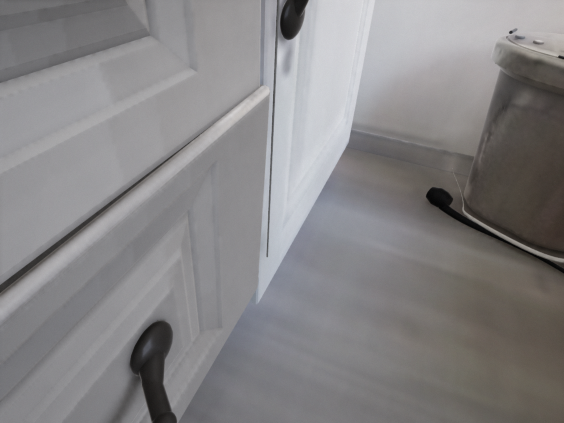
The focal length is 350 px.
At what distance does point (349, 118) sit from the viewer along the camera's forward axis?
0.578 metres

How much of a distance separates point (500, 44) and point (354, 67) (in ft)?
0.745

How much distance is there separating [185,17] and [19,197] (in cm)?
8.9

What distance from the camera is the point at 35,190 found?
0.314ft

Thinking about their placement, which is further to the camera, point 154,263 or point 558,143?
point 558,143

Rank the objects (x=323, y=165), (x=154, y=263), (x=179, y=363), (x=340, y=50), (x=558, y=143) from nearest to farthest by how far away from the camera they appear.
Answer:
(x=154, y=263)
(x=179, y=363)
(x=340, y=50)
(x=323, y=165)
(x=558, y=143)

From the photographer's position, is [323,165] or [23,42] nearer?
[23,42]

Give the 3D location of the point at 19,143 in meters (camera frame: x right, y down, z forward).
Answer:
(-0.067, -0.017, 0.090)

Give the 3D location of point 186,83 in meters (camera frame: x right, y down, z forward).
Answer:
(-0.039, -0.053, 0.145)

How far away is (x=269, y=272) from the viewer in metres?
0.360

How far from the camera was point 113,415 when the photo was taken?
0.158m

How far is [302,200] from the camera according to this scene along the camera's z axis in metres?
0.412

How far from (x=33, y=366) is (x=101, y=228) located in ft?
0.162

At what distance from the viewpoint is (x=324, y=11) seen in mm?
297

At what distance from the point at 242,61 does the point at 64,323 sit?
14.3 centimetres

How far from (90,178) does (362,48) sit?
1.632 ft

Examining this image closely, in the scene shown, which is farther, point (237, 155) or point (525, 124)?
point (525, 124)

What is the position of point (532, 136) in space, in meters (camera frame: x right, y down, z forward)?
(0.374, -0.112, 0.529)

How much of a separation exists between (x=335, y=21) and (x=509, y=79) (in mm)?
351

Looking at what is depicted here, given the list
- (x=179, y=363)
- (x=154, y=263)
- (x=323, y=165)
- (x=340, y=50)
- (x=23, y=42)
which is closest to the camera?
(x=23, y=42)

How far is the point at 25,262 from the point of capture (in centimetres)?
9.9

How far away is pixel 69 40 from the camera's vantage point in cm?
9.8

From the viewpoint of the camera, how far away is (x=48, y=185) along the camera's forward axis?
0.099 meters
